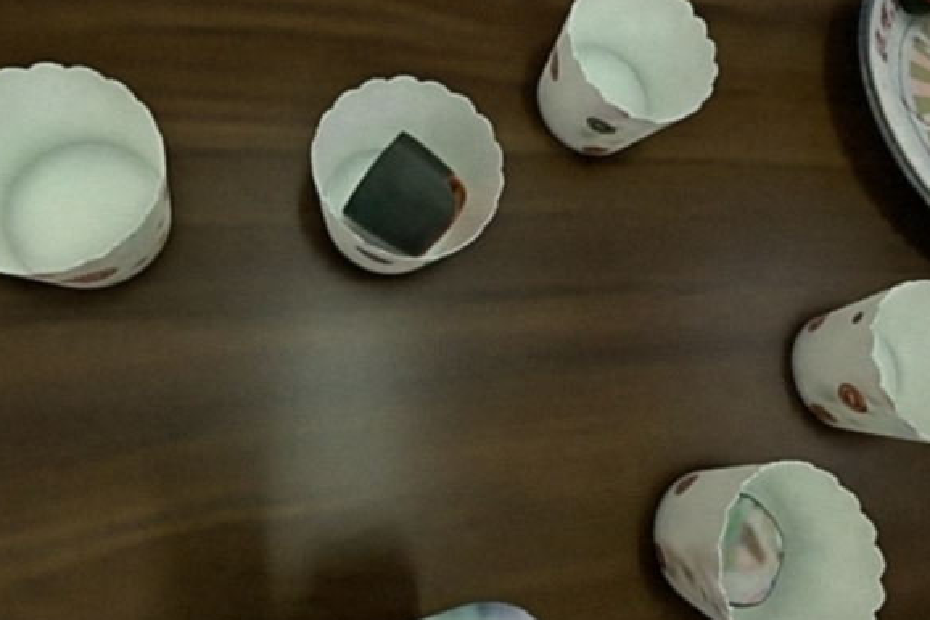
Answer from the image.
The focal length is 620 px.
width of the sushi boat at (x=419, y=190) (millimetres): 29
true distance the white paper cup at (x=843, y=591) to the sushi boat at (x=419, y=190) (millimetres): 193
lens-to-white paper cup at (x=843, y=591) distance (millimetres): 206
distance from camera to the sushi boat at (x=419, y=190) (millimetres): 181
